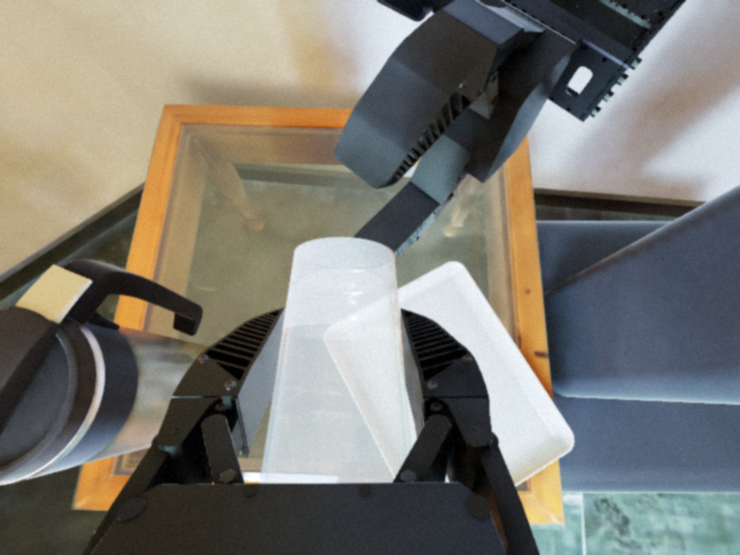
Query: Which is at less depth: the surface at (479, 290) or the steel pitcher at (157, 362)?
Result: The steel pitcher at (157, 362) is nearer the lens.
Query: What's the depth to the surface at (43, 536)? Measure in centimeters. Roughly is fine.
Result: 78 centimeters.
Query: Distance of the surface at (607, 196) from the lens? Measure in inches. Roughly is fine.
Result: Roughly 37 inches.
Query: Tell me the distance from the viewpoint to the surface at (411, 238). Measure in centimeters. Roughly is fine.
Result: Somewhere near 25 centimeters.
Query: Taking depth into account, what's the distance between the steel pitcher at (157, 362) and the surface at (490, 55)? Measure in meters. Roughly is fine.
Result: About 0.31 meters, straight-line.
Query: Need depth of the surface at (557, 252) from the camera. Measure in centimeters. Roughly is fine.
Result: Roughly 68 centimeters.
